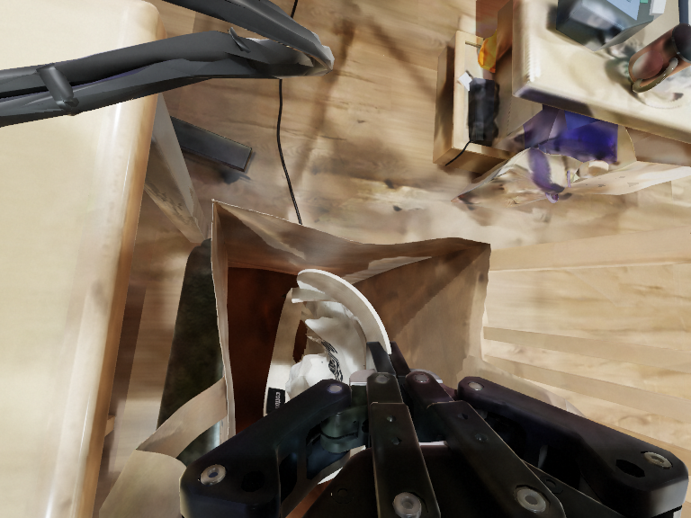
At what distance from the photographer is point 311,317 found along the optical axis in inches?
16.45

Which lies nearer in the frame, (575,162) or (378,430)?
(378,430)

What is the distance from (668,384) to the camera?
4.329ft

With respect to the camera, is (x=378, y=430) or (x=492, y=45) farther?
(x=492, y=45)

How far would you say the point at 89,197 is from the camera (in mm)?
206

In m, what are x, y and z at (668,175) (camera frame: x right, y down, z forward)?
(1.173, -0.302, 1.137)

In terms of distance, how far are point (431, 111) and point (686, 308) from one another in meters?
1.44

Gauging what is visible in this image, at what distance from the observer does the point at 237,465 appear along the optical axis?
0.249 feet

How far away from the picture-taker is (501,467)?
7.2 centimetres

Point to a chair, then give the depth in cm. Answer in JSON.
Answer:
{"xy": [669, 358], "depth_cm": 29.3}

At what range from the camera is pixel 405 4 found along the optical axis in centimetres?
121.7

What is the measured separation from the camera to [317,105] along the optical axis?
42.45 inches

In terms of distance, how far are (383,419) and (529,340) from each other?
419 millimetres

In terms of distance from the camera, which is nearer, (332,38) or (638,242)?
(638,242)

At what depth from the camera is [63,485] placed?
187mm

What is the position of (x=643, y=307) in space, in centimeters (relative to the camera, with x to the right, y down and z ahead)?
(127.1, 20.5, 133.6)

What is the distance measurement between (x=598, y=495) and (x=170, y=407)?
1.748 ft

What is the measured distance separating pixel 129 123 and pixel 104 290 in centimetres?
11.6
